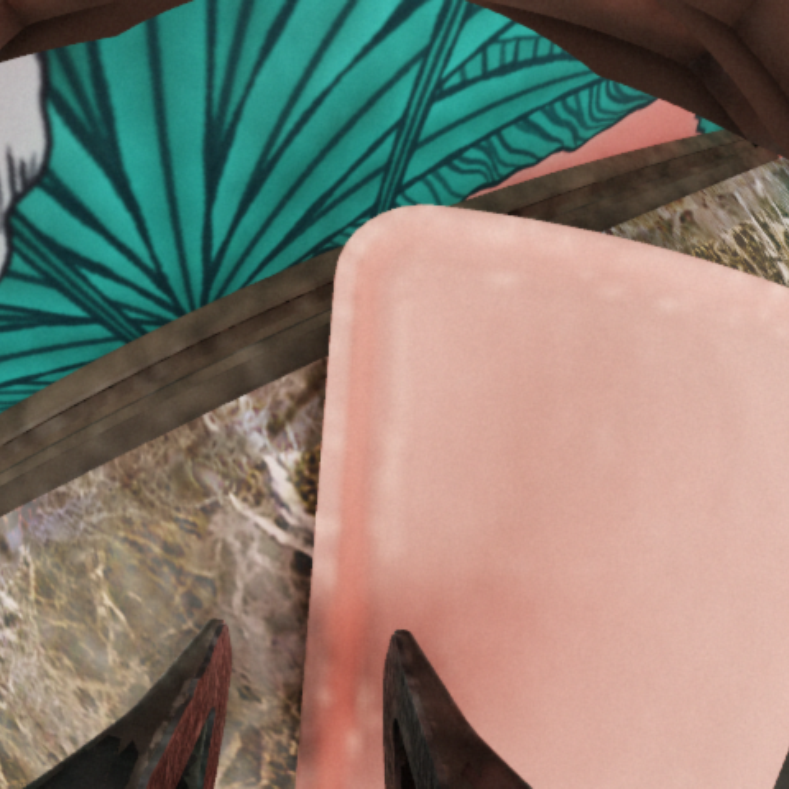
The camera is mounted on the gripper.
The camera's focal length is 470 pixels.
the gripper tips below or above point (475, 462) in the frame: below
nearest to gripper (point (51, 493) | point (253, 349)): point (51, 493)
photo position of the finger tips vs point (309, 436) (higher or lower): lower
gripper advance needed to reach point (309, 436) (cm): 5.2
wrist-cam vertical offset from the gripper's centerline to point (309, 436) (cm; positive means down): -2.3
